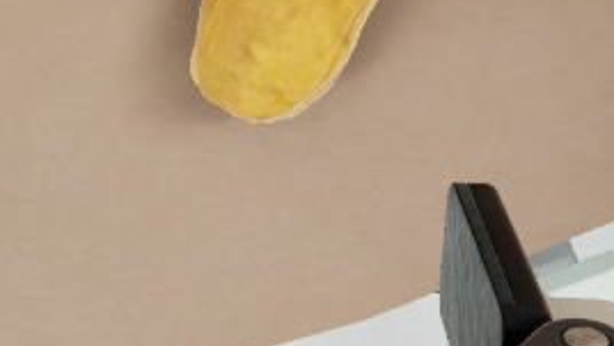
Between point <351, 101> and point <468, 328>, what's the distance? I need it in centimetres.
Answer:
about 27.3 cm
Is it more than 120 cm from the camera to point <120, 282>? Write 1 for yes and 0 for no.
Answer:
0
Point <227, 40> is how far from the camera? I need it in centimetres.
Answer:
about 39.6 cm
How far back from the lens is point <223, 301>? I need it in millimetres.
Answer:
about 497 mm
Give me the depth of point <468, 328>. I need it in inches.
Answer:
about 7.3 in
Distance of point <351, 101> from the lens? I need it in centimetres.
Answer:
about 45.5 cm
